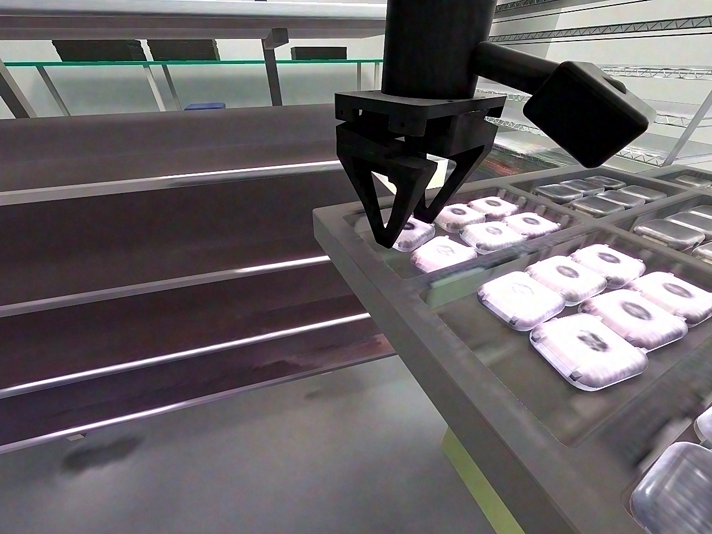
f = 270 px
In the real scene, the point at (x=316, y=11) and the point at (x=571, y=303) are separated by 36 cm, point to point.
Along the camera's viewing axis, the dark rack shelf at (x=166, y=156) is 42 cm out.
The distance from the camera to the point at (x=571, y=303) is 17 cm.
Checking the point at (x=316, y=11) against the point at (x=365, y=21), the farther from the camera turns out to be the point at (x=365, y=21).
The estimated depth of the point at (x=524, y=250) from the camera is 19 cm.
